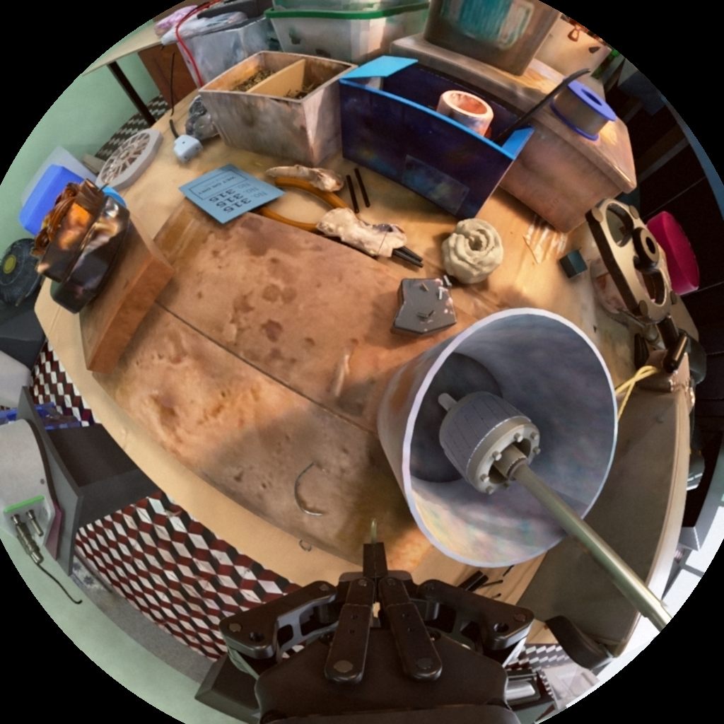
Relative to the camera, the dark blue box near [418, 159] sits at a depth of 0.184m.
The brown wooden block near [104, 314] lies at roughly 0.150m from the camera.
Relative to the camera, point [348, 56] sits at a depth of 0.154m.
